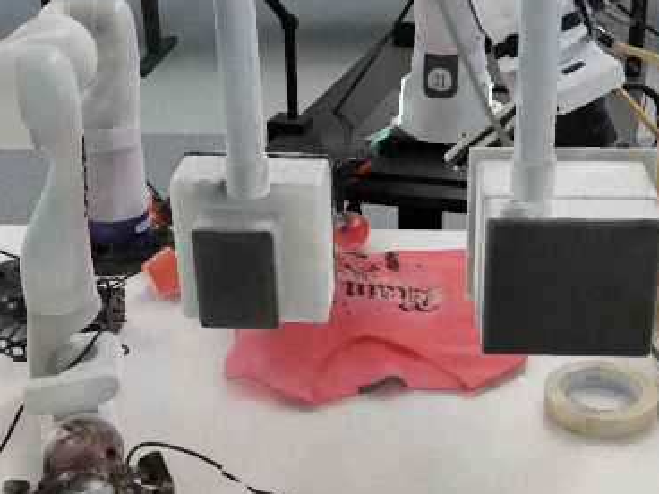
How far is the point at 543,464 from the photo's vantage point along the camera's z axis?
1.004 m

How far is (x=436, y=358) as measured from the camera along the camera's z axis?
3.844 ft

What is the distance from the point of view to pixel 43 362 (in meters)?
1.086

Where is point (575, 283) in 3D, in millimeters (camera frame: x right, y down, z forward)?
(152, 23, 643)

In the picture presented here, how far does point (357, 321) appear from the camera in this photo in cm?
121.7

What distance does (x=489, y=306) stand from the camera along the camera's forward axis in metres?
0.655

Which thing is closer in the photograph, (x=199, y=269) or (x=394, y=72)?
(x=199, y=269)

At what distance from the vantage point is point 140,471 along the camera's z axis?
94.6cm

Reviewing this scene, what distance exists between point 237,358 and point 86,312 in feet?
0.577

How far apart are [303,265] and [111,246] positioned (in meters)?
0.788

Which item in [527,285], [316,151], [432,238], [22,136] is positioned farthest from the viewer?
[316,151]

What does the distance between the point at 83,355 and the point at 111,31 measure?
439mm

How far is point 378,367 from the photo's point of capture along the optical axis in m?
1.164

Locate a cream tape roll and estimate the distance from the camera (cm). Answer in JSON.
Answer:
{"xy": [607, 371], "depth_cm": 111.2}

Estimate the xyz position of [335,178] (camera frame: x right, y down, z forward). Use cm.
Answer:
(1.0, -10.3, 158.3)

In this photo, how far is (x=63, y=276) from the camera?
1.036 meters

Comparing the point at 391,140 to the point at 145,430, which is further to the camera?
the point at 391,140

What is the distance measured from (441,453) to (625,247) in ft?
1.476
